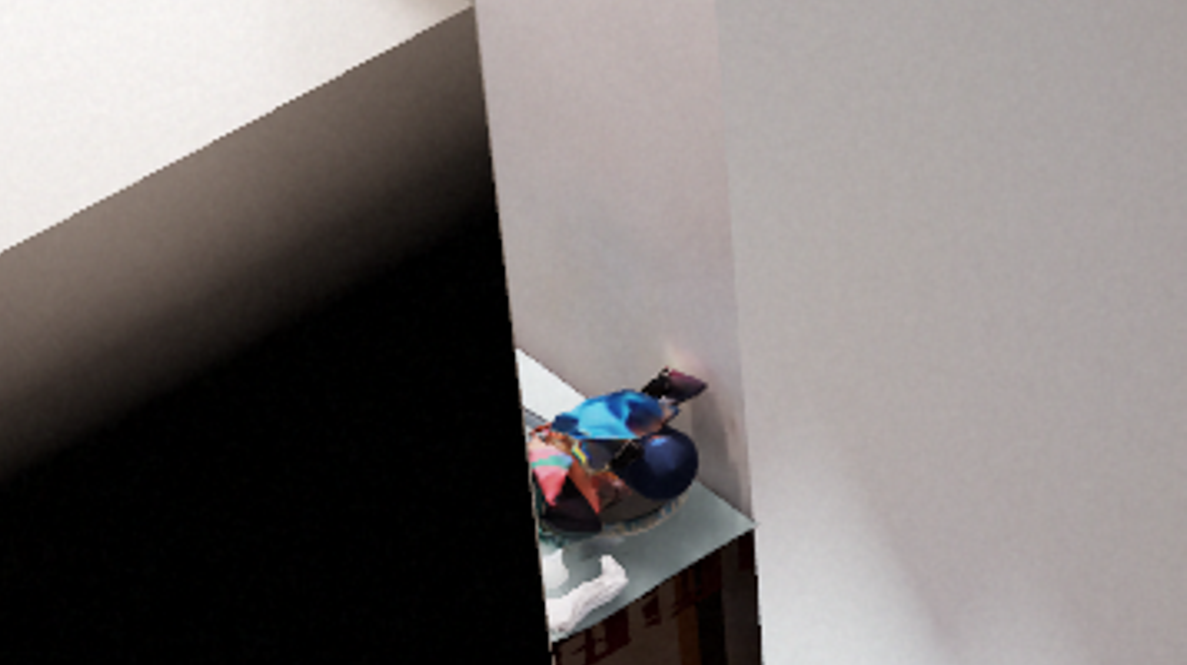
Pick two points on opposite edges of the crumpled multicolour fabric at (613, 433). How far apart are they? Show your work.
Real size ≈ 12.8 cm
Edge pixels: (595, 395), (642, 494)
Size in pixels = √((642 − 595)² + (494 − 395)²) = 110 px
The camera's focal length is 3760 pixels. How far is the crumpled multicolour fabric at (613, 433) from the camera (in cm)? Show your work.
Depth = focal length × real size / size in pixels = 3760 × 12.8 / 110 = 437.5 cm
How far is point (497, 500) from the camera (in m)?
3.483
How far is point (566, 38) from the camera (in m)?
4.233
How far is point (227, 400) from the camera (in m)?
3.222
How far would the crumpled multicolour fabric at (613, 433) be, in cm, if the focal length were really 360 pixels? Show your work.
Depth = focal length × real size / size in pixels = 360 × 12.8 / 110 = 41.9 cm
